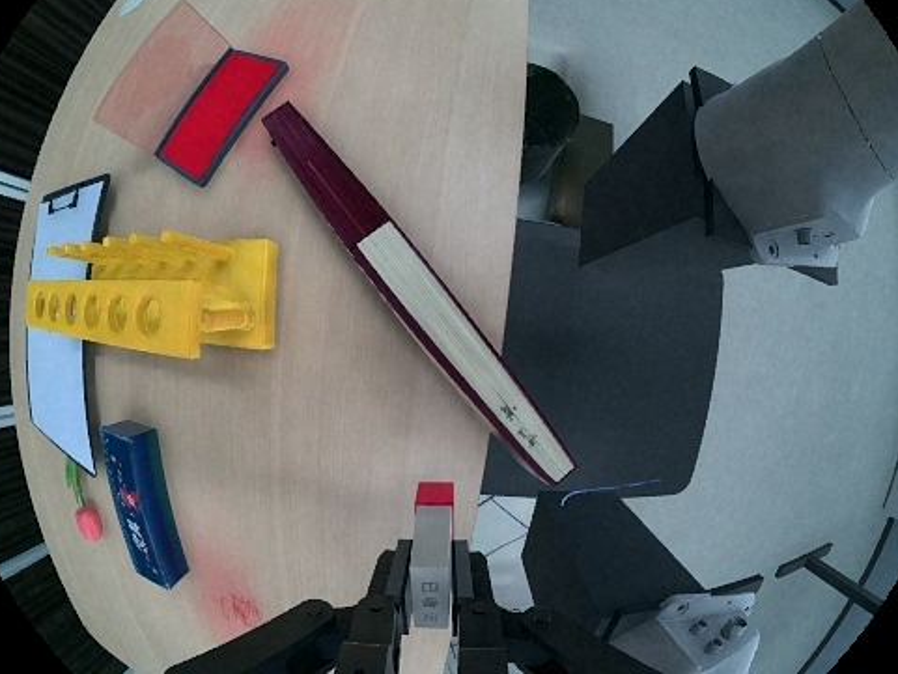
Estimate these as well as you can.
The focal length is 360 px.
**Question:** What forward distance along the gripper's axis separates the fingertips from the pink tulip?
**Answer:** 98 mm.

**Question:** In the gripper frame, how far must I translate up or down so I'm aligned with the clipboard at <68, 376>?
**Answer:** Up 37 mm.

**Question:** Quick one: lateral offset from the jaws to the clipboard at <68, 376>?
**Answer:** Left 388 mm.

